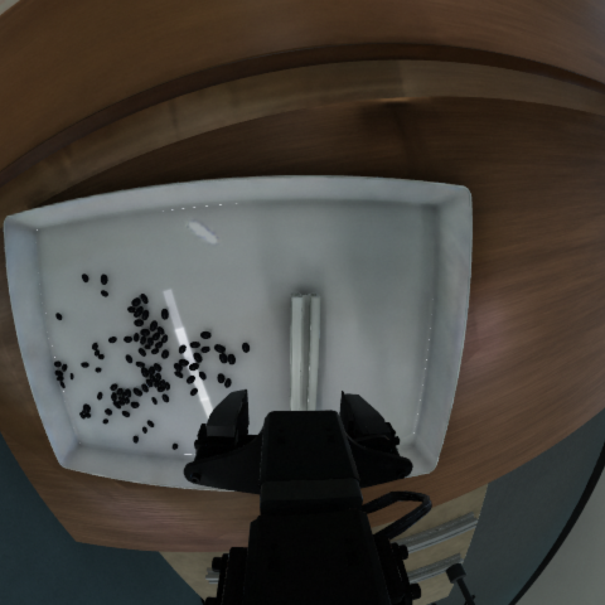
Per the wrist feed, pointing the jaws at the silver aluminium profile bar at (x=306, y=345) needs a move up.
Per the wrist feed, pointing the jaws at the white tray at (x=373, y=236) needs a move up.
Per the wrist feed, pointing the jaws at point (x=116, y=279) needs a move up.
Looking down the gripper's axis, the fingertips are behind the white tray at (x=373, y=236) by 7.4 cm.
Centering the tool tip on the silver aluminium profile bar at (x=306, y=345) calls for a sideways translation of 1.1 cm right.
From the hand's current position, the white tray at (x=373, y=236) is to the right.
